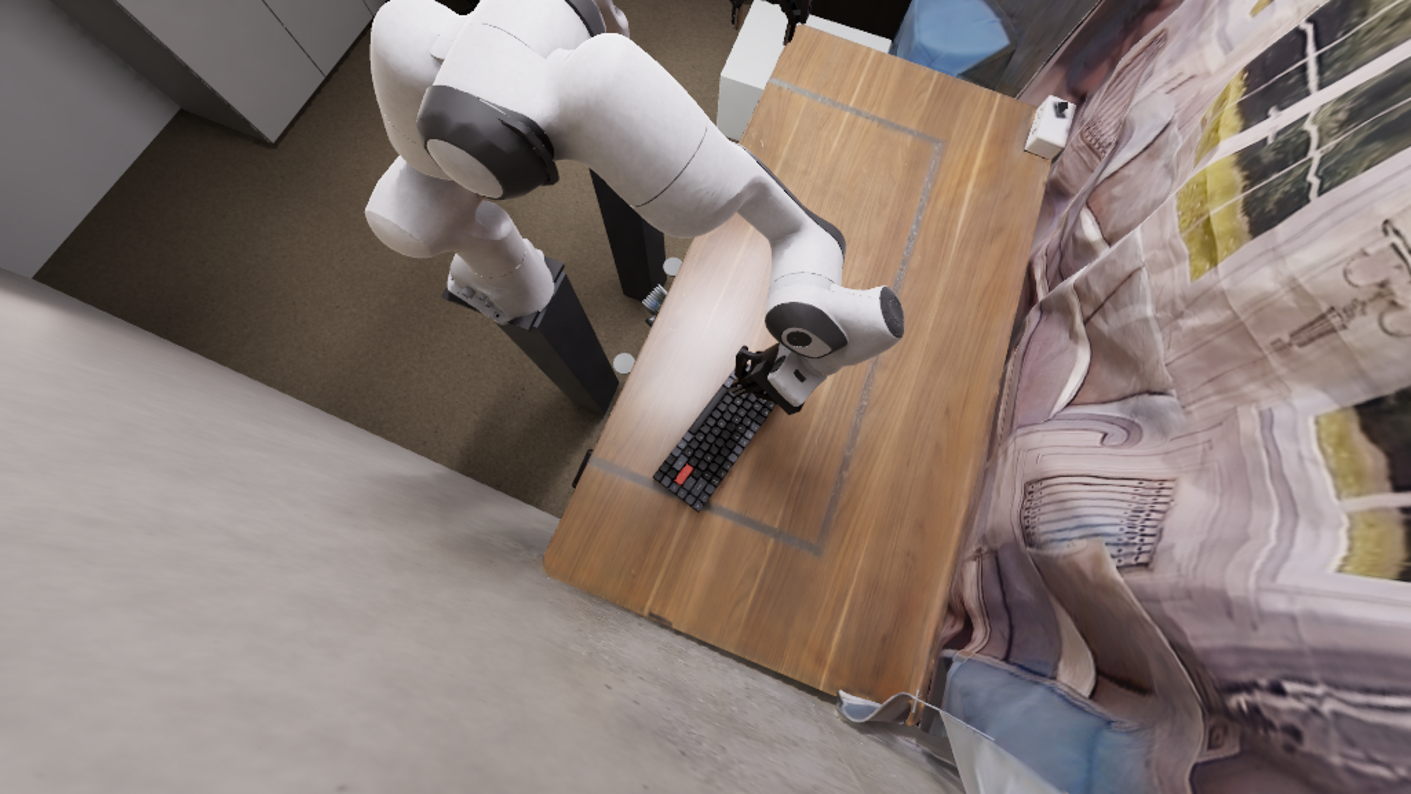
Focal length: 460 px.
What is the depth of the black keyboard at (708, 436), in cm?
92.0
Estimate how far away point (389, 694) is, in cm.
34.7
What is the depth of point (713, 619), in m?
0.858
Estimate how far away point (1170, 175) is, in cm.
74.8
